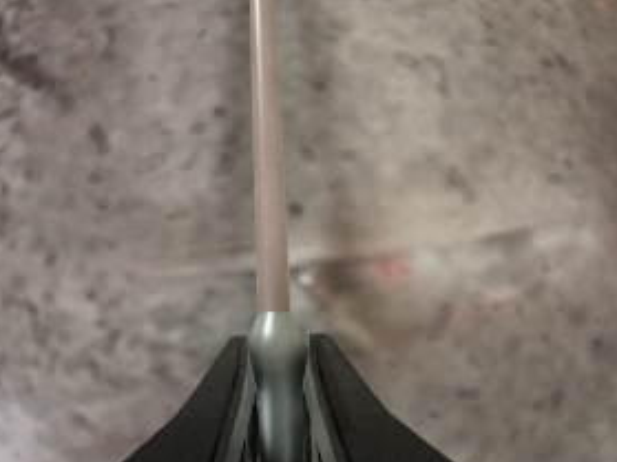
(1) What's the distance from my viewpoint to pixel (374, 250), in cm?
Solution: 12.4 centimeters
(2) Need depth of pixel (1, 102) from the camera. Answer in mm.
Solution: 132 millimeters
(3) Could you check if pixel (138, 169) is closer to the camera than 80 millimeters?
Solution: no
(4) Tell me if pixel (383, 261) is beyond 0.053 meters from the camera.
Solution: yes
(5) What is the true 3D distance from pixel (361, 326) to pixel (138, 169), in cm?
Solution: 7.4 centimeters
